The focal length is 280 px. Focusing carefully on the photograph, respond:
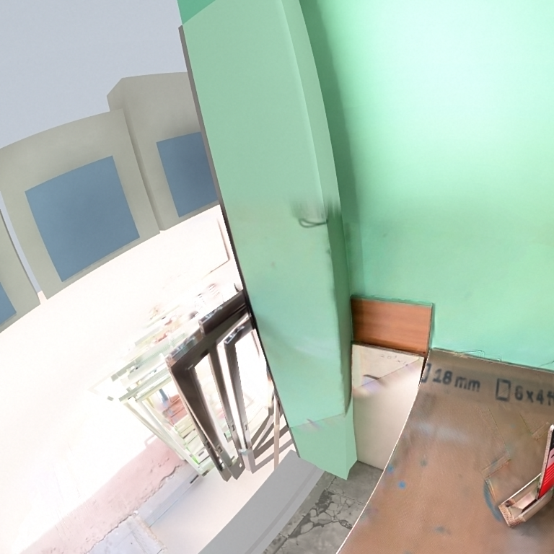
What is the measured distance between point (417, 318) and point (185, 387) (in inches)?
25.40

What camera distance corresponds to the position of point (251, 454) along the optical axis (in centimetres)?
130.8

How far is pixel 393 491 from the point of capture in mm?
367

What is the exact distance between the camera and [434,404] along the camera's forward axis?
1.630 ft

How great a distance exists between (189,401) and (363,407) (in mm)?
593

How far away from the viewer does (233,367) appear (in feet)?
3.110

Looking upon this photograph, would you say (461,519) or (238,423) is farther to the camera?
(238,423)

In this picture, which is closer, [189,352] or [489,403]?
[489,403]

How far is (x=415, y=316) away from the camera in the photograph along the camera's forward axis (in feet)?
2.022

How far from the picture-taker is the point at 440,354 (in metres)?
0.606

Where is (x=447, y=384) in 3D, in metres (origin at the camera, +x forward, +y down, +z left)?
(0.526, 0.247, -0.391)

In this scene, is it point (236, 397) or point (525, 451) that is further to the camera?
point (236, 397)

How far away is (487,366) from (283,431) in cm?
141.9

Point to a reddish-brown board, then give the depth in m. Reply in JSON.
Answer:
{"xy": [394, 327], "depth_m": 0.672}

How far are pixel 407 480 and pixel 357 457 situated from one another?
0.920 m

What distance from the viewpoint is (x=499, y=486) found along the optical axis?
0.288 metres

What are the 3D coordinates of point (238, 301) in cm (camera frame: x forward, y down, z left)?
(81.0, 7.1, 11.3)

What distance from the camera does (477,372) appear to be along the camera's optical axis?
0.521 m
